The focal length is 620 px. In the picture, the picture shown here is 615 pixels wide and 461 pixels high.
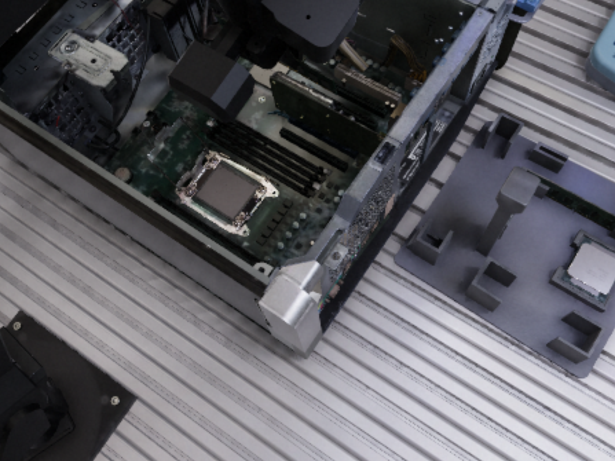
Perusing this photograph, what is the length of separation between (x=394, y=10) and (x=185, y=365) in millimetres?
441

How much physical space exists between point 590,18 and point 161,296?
0.618m

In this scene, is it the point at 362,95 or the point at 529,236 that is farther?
the point at 362,95

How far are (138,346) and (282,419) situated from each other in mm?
176

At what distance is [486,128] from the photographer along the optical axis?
0.724 meters

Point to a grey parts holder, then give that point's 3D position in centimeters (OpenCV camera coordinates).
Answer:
(506, 208), at (17.8, -2.0, 56.6)

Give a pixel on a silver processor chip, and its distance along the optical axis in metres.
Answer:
(597, 270), 0.643 metres

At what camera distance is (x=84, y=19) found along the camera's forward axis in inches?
27.30

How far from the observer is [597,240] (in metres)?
0.657

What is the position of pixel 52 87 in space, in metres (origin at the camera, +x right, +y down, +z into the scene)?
(-0.281, -0.157, 0.661)

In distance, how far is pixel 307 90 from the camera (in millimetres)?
654

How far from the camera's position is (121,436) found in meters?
0.629

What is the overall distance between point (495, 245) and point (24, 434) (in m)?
0.500

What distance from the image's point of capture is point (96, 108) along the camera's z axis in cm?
73.7

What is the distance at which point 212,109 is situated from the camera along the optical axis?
0.450m

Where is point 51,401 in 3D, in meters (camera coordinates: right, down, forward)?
(-0.248, 0.165, 0.581)

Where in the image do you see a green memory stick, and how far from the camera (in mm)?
[584,211], 669 mm

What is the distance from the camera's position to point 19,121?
56.9 cm

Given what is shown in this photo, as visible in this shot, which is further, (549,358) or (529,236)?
(529,236)
